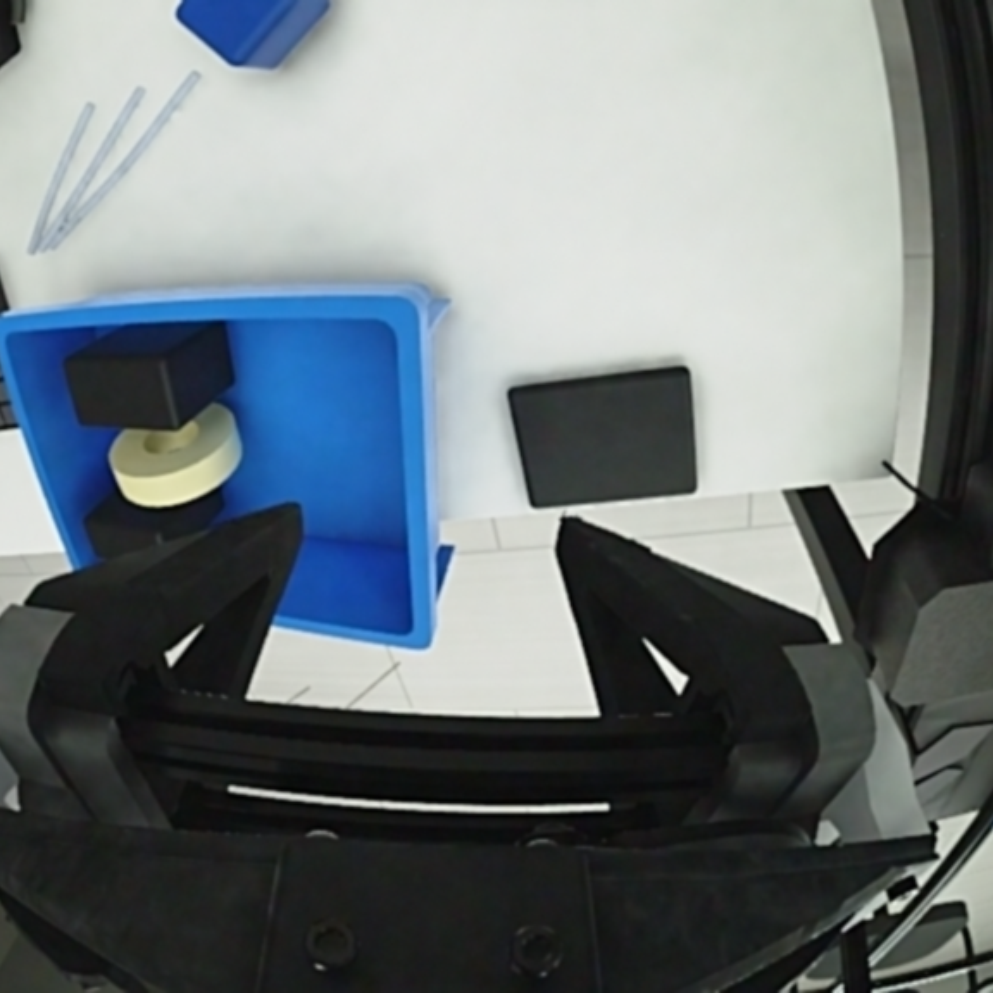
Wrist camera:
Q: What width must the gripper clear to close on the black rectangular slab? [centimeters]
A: 8.9
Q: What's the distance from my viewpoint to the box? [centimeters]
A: 27.6
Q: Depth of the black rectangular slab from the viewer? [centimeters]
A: 29.8
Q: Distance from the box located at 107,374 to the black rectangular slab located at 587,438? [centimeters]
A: 23.6
